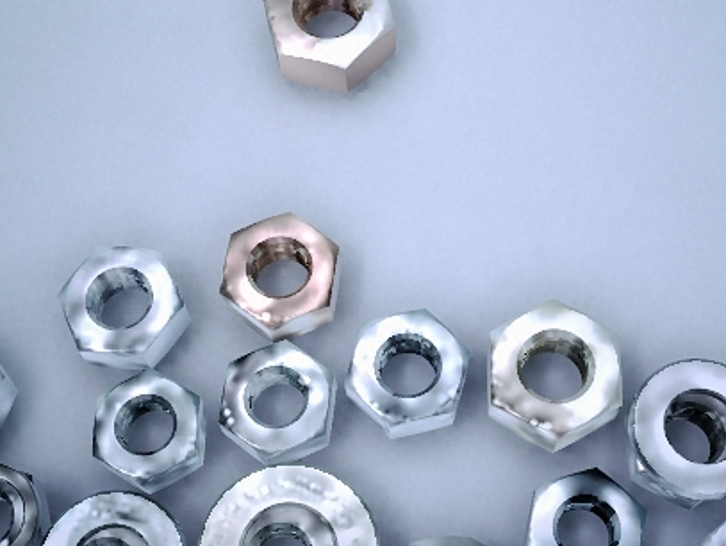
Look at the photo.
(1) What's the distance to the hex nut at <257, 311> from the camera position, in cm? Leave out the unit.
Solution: 15.2
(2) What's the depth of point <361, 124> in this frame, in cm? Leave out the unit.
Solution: 17.0
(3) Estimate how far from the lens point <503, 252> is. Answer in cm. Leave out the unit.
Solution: 16.2
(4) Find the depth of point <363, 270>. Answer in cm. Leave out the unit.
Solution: 16.2
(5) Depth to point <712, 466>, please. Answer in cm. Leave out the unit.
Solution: 14.2
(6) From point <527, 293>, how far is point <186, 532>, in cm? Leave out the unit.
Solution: 5.1
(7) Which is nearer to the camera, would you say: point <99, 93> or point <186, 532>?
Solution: point <186, 532>
